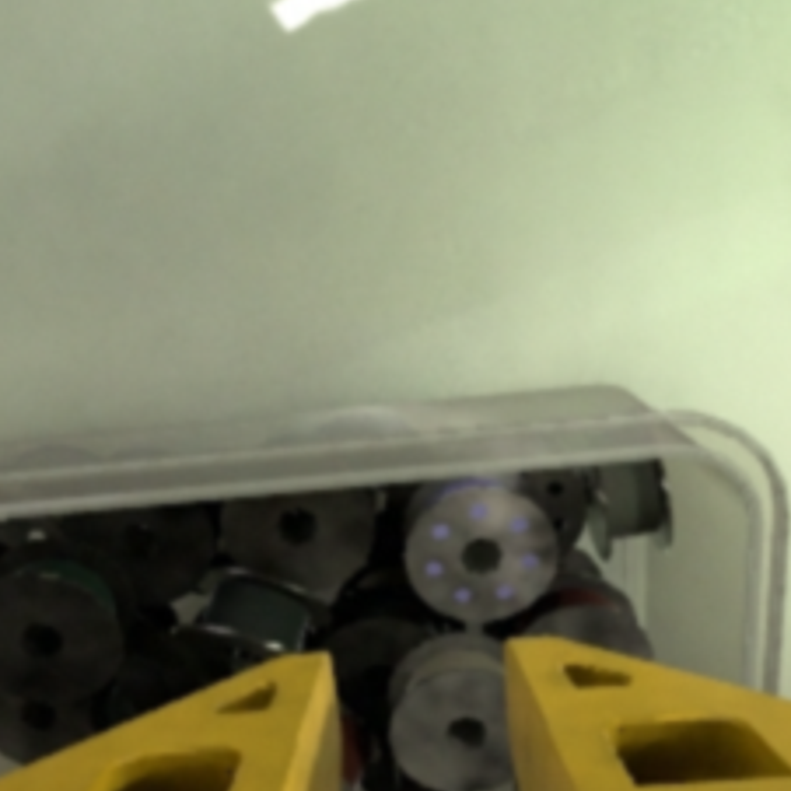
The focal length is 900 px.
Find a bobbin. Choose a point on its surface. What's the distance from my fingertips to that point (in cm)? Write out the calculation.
Where the fingertips would meet: pixel (420, 687), depth ≈ 9.7 cm
Bobbin: pixel (512, 530), depth ≈ 12.3 cm
Ahead = object depth - fingertip depth = 12.3 - 9.7 = 2.6 cm
Right of the fingertips ≈ 1.4 cm
Down from the fingertips ≈ -1.3 cm
Total distance = sqrt(ahead^2 + right^2 + down^2) = sqrt(2.6^2 + 1.4^2 + (-1.3)^2) = 3.2 cm
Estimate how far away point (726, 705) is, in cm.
7.3
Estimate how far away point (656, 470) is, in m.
0.120
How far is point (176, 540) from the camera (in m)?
0.123
